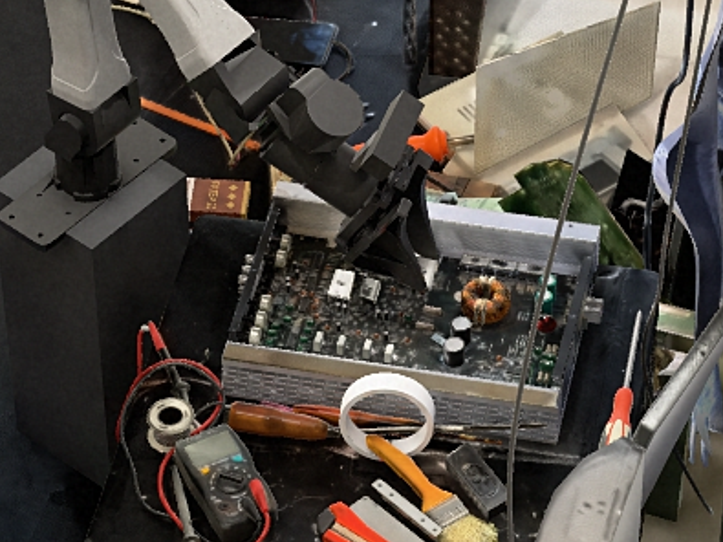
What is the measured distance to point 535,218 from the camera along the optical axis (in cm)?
388.2

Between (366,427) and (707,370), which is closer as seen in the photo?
(707,370)

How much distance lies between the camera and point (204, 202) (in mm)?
4481

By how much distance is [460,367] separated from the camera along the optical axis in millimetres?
3793

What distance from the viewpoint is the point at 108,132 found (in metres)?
3.894

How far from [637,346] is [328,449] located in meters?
0.327

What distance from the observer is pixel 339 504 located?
3663 millimetres

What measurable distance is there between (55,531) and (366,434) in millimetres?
555

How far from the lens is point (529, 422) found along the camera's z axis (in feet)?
12.248

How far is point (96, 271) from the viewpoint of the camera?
396.0 cm

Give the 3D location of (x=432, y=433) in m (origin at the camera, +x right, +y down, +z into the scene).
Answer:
(0.068, 0.154, 3.742)

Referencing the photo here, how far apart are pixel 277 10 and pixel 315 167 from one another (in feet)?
3.494

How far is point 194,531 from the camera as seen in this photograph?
3668 millimetres

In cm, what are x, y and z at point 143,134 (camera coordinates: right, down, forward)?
(-22.3, -14.0, 404.5)

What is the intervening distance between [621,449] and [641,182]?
3.709 ft

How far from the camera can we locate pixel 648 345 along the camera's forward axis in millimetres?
3836

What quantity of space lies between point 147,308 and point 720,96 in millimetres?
758

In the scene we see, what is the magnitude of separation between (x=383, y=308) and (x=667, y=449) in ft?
1.321

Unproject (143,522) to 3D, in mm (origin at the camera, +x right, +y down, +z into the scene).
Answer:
(-203, 235, 3680)

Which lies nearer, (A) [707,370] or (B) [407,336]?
(A) [707,370]

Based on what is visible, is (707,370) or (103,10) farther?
(103,10)
